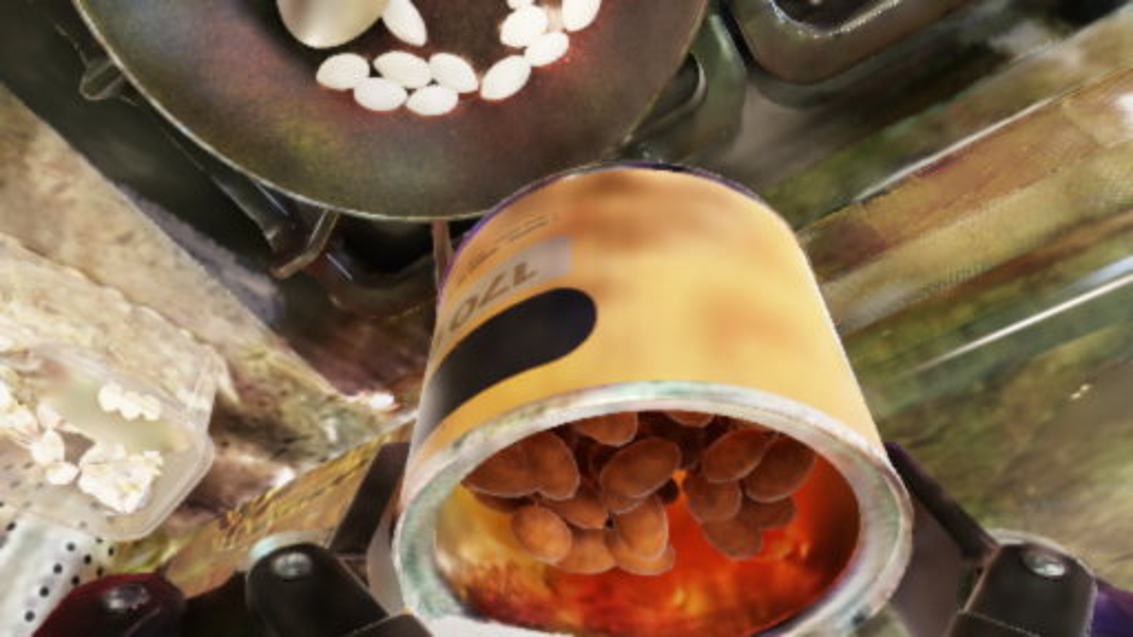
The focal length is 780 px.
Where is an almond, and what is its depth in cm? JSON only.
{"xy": [733, 542], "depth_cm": 15.1}
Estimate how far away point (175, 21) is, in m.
0.263
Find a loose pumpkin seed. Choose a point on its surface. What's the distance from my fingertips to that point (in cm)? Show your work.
Where the fingertips would meet: at (631, 460), depth: about 15.7 cm
Loose pumpkin seed: at (518, 21), depth: about 27.4 cm
Forward = object depth - fingertip depth = 27.4 - 15.7 = 11.7 cm
Right of the fingertips: about -3.0 cm
Down from the fingertips: about -13.4 cm
Total distance = sqrt(forward^2 + right^2 + down^2) = sqrt(11.7^2 + (-3.0)^2 + (-13.4)^2) = 18.0 cm
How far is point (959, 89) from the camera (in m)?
0.355
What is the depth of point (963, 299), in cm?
24.3
